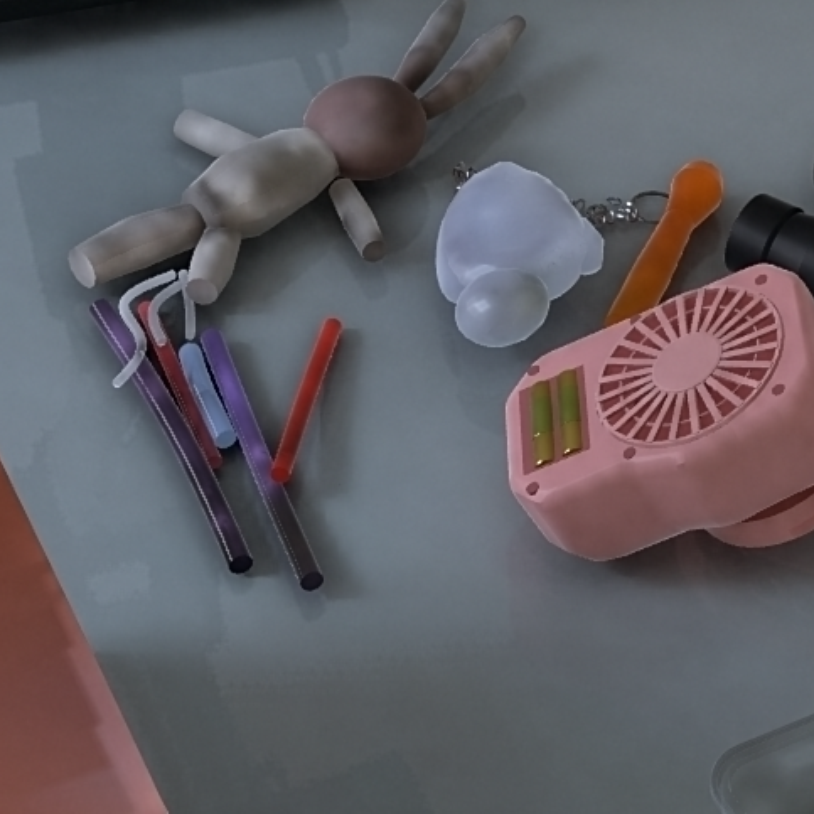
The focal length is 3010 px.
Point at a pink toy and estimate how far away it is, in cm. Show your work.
Location: (755, 351)
Opposite edges: (632, 317), (732, 544)
Size in the image = √((732 − 632)² + (544 − 317)²) = 248 px
Real size ≈ 8.3 cm
Distance = focal length × real size ÷ size in the image = 3010 × 8.3 ÷ 248 = 100.7 cm
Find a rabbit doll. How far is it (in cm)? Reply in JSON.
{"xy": [376, 130], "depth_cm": 114.6}
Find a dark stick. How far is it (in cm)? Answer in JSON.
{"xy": [184, 454], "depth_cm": 103.0}
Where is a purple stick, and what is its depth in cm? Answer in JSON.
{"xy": [258, 464], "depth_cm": 102.8}
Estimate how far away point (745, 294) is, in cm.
99.9
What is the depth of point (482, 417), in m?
1.06
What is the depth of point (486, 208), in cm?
110.5
